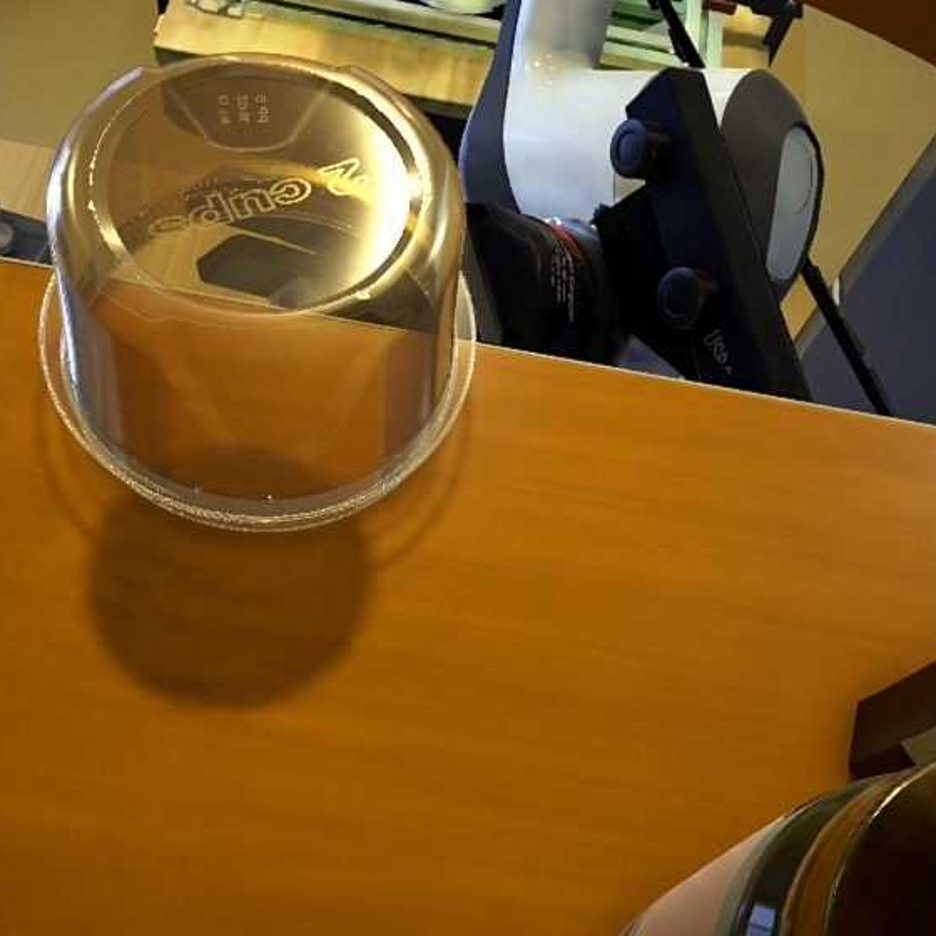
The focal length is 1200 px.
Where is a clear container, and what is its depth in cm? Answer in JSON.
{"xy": [216, 348], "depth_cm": 25.8}
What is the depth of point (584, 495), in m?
0.335
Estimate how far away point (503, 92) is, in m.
0.603
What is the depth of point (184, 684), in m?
0.298
